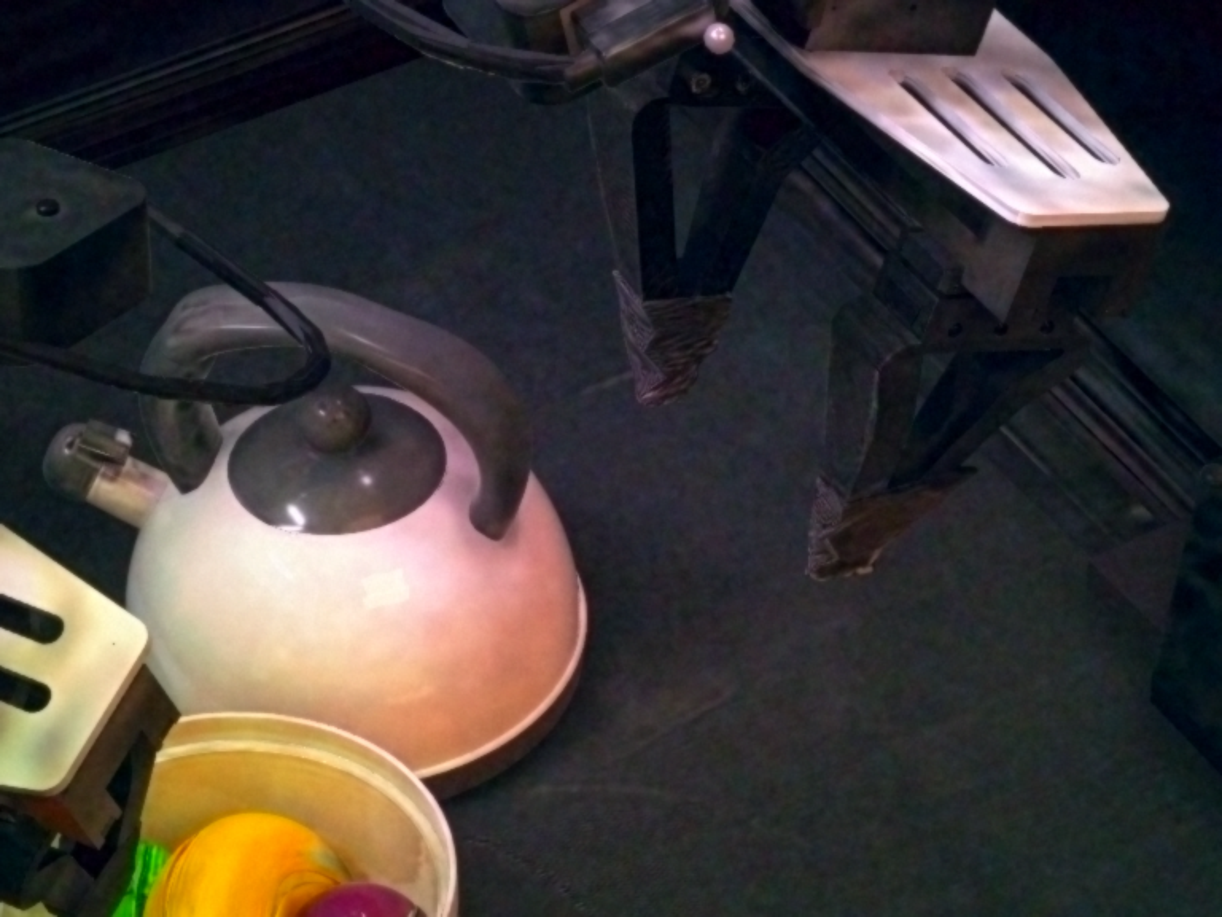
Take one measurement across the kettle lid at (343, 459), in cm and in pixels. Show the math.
Actual size ≈ 5.6 cm
Endpoints: (245, 509), (426, 418)
Size in the image = √((426 - 245)² + (509 - 418)²) = 203 px
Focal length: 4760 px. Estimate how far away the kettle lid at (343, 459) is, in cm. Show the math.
Distance from the camera = focal length · actual size / size in the image = 4760 · 5.6 / 203 = 131.3 cm
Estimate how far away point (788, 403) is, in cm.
136.7
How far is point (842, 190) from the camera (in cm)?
143.2
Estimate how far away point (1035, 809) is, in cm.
124.1
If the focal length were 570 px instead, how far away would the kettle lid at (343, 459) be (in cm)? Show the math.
Distance from the camera = focal length · actual size / size in the image = 570 · 5.6 / 203 = 15.7 cm
